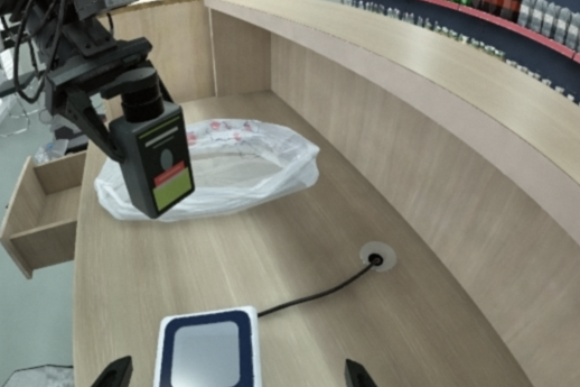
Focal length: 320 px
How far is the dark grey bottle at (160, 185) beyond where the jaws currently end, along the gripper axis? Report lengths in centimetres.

Approx. 18.8 cm.

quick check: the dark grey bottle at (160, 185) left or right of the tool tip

Looks like left.

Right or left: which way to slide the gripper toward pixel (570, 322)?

Pretty sure it's right.

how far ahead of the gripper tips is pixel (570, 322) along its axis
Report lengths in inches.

2.1 in in the pointing direction.

